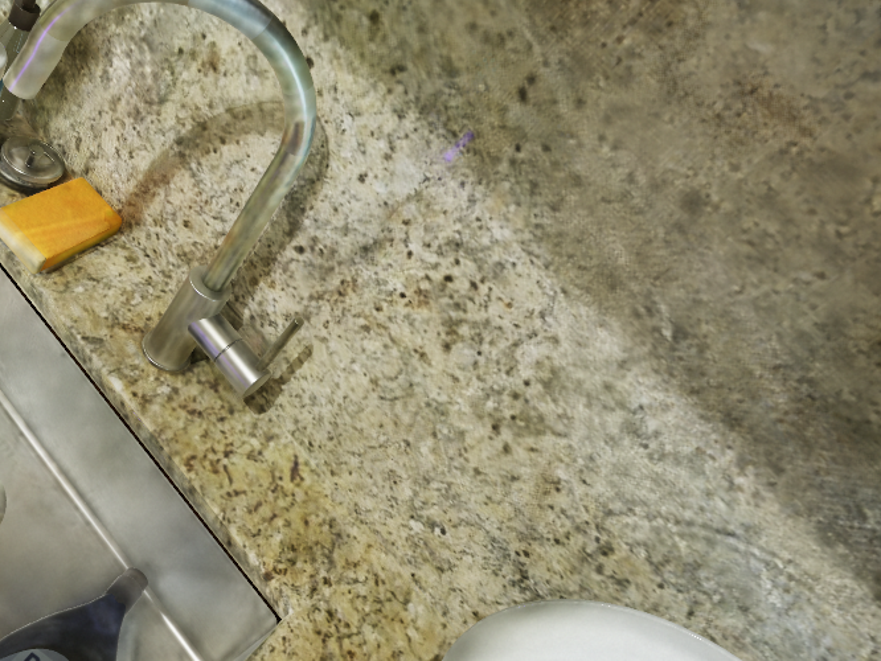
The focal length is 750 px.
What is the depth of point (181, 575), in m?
0.684
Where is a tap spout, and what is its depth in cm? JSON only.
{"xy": [303, 113], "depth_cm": 54.1}
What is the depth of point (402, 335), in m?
0.634
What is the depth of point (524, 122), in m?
0.528
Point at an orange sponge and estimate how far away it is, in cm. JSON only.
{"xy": [68, 233], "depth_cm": 72.4}
